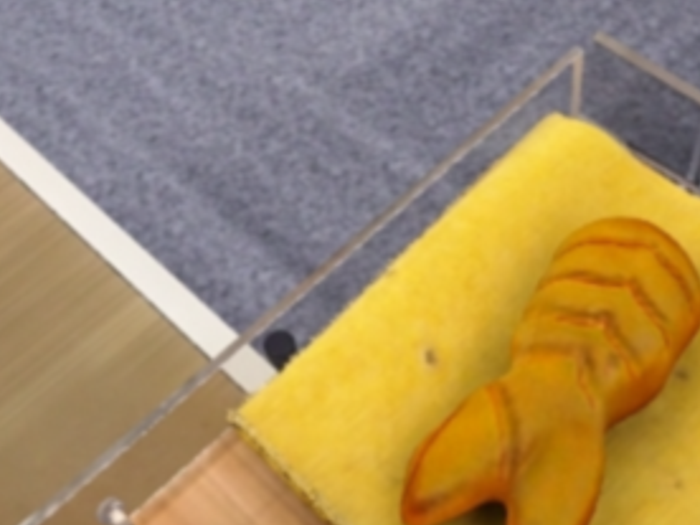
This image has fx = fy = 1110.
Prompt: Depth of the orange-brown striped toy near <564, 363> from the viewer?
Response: 193 mm

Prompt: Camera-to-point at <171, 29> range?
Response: 1131 mm

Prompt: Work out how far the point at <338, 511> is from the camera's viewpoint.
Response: 204 mm

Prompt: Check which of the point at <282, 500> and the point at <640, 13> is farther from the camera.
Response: The point at <640, 13>

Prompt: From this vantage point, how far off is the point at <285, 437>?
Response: 211 mm

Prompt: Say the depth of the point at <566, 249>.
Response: 213 mm

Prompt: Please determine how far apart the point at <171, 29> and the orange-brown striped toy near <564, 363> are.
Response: 996 mm

